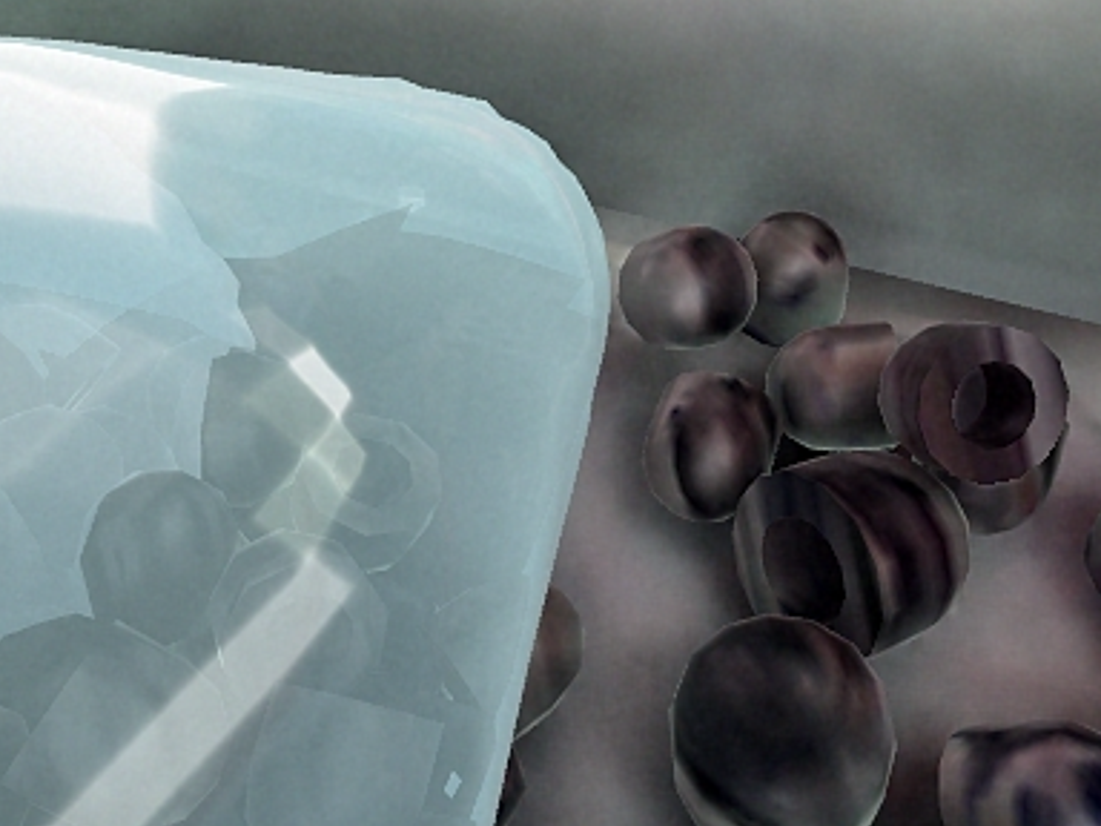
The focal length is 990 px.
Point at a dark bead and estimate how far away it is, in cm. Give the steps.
Pixel: (809, 767)
Edges: (674, 752), (893, 732)
Apparent size = sqrt((893 - 674)^2 + (752 - 732)^2) = 220 px
Physical size ≈ 1.7 cm
Depth = focal length * physical size / apparent size = 990 * 1.7 / 220 = 7.7 cm
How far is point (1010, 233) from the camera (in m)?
0.11
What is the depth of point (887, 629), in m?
0.08
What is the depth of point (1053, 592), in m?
0.10
